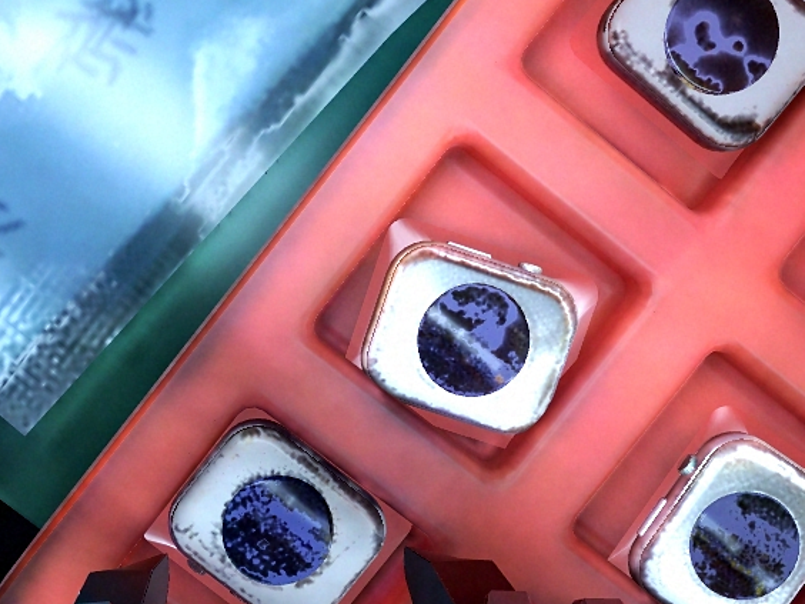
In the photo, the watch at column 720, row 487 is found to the right of the gripper.
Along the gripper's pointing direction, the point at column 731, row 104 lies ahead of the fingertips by 7 mm.
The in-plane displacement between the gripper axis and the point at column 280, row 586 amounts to 1 mm left and 8 mm down.
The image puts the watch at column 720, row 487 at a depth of 240 mm.
